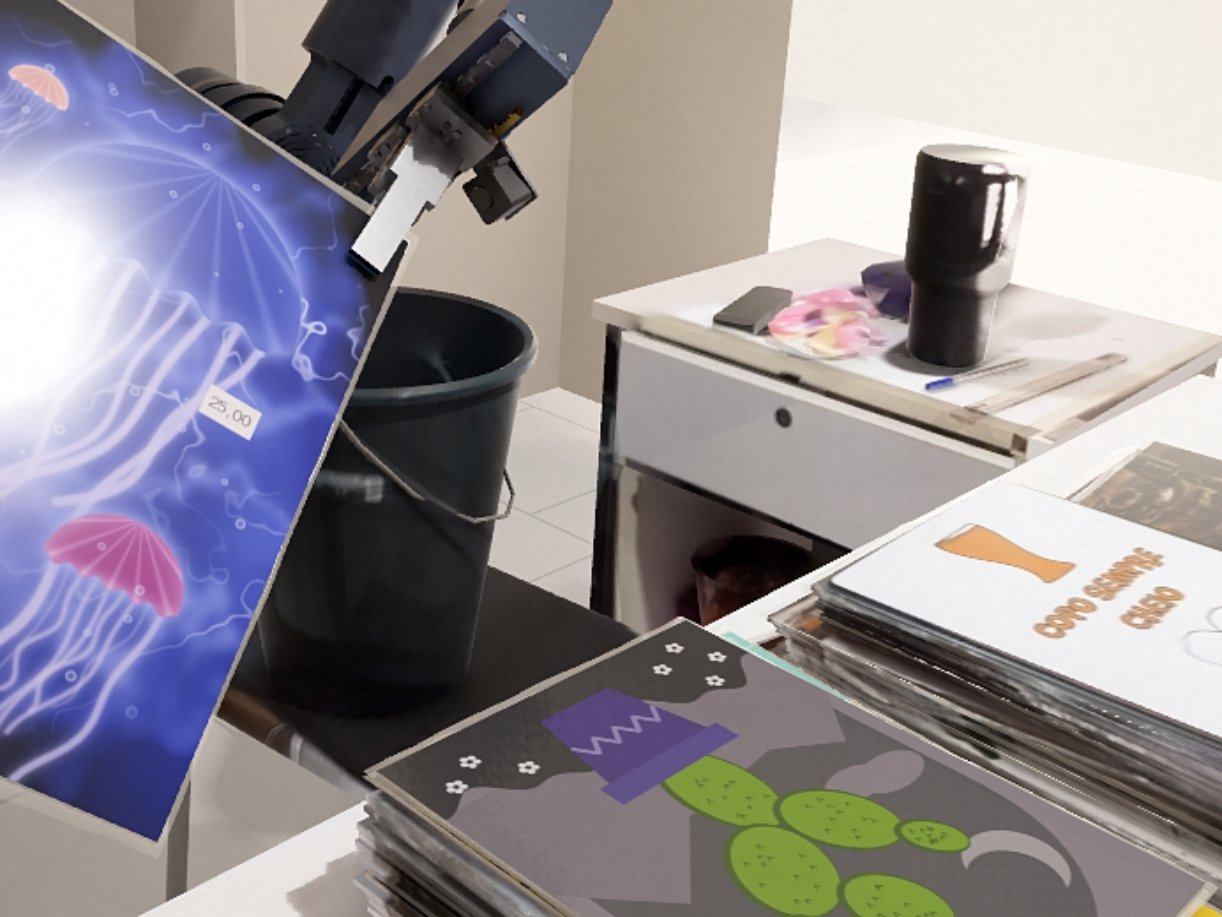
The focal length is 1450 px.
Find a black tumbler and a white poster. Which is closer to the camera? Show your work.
Black tumbler: at (956, 241), depth: about 139.2 cm
White poster: at (1189, 656), depth: about 69.9 cm
Comparison: 69.9 < 139.2
Answer: white poster
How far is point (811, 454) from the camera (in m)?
1.446
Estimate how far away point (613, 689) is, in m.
0.703
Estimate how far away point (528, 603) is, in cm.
155.6
